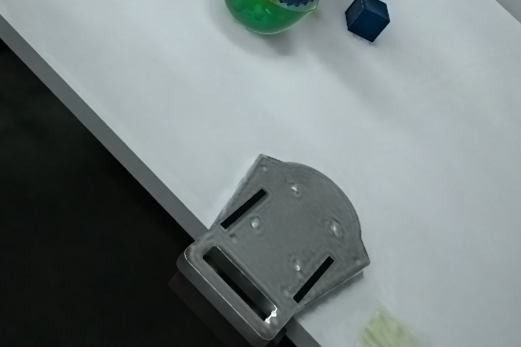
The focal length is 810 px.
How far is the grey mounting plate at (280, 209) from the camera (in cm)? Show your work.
Physical size ≈ 14.7 cm
Edges: (224, 205), (315, 301)
Size in pixels = √((315 − 224)² + (301 − 205)²) = 132 px
Depth = focal length × physical size ÷ size in pixels = 810 × 14.7 ÷ 132 = 90.2 cm
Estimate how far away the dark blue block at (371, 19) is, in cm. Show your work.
Physical size ≈ 7.7 cm
Edges: (348, 6), (385, 27)
Size in pixels = √((385 − 348)² + (27 − 6)²) = 43 px
Depth = focal length × physical size ÷ size in pixels = 810 × 7.7 ÷ 43 = 145.0 cm
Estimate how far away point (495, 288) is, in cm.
113.1
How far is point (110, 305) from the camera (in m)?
1.513
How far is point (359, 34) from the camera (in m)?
1.406
